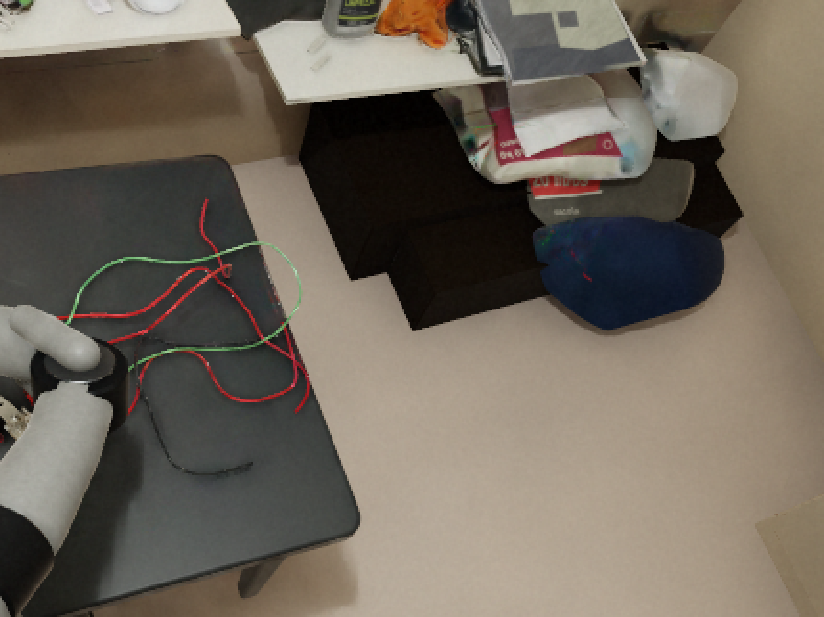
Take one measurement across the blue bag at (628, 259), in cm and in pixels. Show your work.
Actual size ~ 26.9 cm
Edges: (627, 216), (631, 323)
Size in the image = sqrt((631 - 627)**2 + (323 - 216)**2) = 107 px
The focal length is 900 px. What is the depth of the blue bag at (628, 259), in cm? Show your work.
Depth = focal length * actual size / size in the image = 900 * 26.9 / 107 = 226.3 cm
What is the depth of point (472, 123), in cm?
209.3
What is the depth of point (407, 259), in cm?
213.6
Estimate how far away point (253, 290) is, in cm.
134.6
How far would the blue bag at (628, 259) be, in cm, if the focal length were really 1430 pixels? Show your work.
Depth = focal length * actual size / size in the image = 1430 * 26.9 / 107 = 359.5 cm
